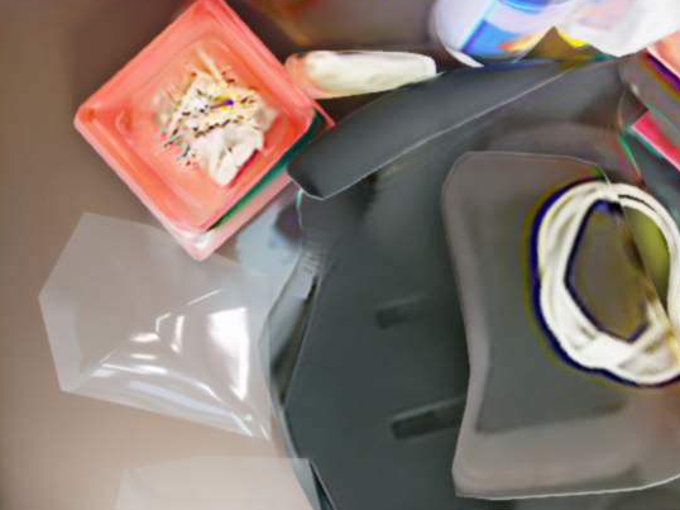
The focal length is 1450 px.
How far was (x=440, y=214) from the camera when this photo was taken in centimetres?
80.2

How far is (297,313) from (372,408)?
6.6 centimetres

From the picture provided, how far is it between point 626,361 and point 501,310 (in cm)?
7.1

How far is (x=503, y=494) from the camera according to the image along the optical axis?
75.5 centimetres

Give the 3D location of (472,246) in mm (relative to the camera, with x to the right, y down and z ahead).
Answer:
(70, -5, 765)

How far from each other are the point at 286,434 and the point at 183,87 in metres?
0.198

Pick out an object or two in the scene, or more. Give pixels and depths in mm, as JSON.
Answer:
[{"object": "coiled white cable", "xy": [674, 243], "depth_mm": 800}, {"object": "clear plastic packaging", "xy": [115, 299], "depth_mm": 774}]

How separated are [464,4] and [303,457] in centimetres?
26.5

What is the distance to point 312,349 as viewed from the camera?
2.620 feet

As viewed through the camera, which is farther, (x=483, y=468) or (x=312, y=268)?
(x=312, y=268)

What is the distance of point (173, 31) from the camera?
761 millimetres

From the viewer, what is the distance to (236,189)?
79.8 centimetres

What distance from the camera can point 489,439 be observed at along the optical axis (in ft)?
2.466

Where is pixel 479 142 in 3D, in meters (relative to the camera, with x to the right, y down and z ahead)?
(0.077, -0.062, 0.804)

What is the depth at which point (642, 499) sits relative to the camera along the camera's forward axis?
801 millimetres

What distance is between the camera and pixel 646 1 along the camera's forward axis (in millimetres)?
682
